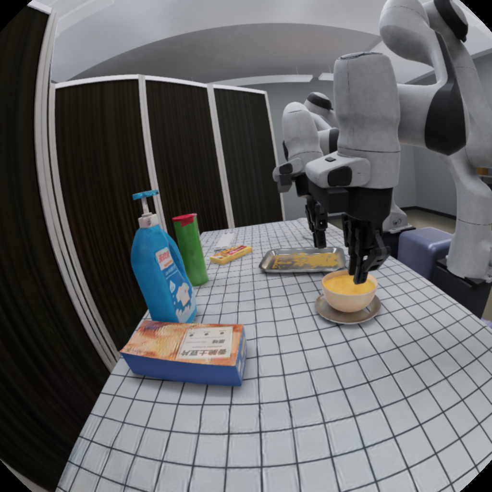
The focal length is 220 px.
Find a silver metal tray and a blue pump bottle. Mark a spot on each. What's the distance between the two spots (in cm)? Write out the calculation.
Silver metal tray: pixel (291, 255), depth: about 74.9 cm
Blue pump bottle: pixel (159, 275), depth: about 36.6 cm
Offset across the image: about 30.3 cm
Depth offset = 74.9 - 36.6 = 38.3 cm
Distance = sqrt(offset across the image^2 + depth offset^2) = sqrt(30.3^2 + 38.3^2) = 48.8 cm
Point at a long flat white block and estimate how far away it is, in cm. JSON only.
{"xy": [227, 239], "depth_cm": 103.9}
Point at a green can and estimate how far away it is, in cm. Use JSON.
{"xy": [185, 230], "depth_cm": 58.8}
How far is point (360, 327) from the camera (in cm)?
35.0
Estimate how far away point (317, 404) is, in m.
0.23
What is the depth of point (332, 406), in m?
0.22
